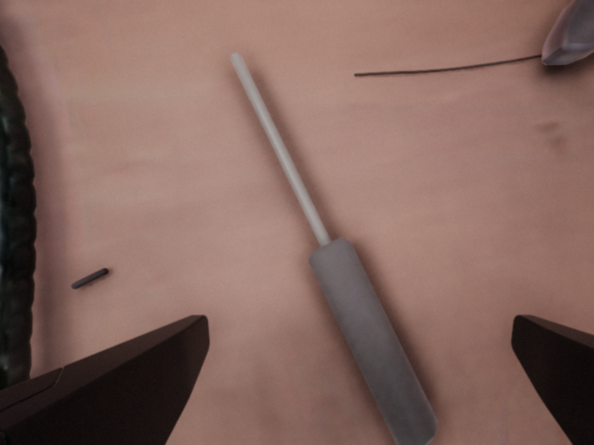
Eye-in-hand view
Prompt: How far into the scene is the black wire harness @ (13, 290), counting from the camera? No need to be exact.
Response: 12 centimeters

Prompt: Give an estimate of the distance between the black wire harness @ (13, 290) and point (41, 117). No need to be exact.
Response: 7 centimeters

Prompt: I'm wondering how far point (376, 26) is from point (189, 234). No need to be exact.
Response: 11 centimeters

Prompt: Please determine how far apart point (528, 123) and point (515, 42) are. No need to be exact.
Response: 3 centimeters

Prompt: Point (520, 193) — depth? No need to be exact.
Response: 12 centimeters

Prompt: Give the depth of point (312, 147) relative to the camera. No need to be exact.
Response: 12 centimeters

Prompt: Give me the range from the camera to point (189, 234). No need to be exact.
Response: 13 centimeters

